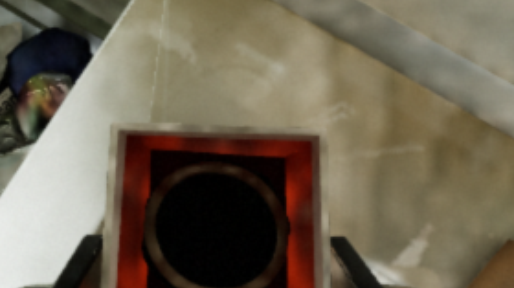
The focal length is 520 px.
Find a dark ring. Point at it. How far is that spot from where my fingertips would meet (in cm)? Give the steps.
Where the fingertips would meet: at (214, 254), depth ≈ 16.7 cm
Dark ring: at (270, 276), depth ≈ 18.6 cm
Forward = object depth − fingertip depth = 18.6 − 16.7 = 1.9 cm
Right of the fingertips ≈ 2.0 cm
Down from the fingertips ≈ 1.4 cm
Straight-line distance = √(forward² + right² + down²) = √(1.9² + 2.0² + 1.4²) = 3.1 cm
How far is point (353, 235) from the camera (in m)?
0.251
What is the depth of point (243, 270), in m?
0.191
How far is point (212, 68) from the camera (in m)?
0.267
